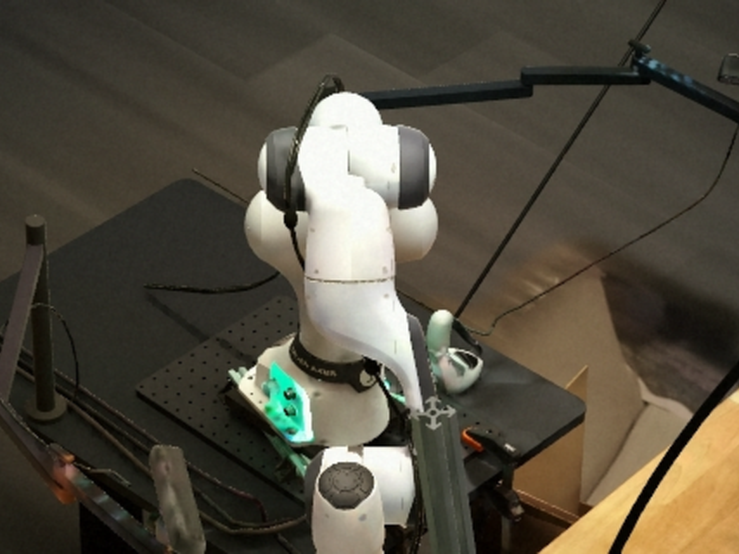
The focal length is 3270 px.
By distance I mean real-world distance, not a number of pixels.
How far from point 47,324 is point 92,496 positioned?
60.3 cm

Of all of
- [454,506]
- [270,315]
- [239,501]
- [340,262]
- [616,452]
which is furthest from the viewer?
[616,452]

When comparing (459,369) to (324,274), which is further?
(459,369)

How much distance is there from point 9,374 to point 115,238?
30.74 inches

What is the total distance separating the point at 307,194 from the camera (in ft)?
13.134

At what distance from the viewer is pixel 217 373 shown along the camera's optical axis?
15.453 feet

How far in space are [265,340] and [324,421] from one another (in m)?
0.295

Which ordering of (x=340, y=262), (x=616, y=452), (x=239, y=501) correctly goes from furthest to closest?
(x=616, y=452) → (x=239, y=501) → (x=340, y=262)

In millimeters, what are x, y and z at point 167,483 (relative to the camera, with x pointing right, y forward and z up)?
(-238, 3845, -243)

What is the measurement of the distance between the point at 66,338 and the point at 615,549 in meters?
1.698

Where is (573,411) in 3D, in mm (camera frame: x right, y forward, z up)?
(292, 4681, -192)

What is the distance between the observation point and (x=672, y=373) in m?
5.851

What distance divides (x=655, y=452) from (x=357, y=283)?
183.1 cm

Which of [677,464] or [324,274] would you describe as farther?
[677,464]

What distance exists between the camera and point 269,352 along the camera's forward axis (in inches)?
180.40

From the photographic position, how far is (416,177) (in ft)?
13.186

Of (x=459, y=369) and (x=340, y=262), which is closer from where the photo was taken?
(x=340, y=262)

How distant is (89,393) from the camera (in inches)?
183.98

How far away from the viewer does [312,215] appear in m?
3.974

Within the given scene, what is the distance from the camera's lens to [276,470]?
4.533m

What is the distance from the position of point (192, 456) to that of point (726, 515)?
0.748 metres

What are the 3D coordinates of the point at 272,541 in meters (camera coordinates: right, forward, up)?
(-0.132, 4.446, -0.359)

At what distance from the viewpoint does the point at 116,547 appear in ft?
16.908
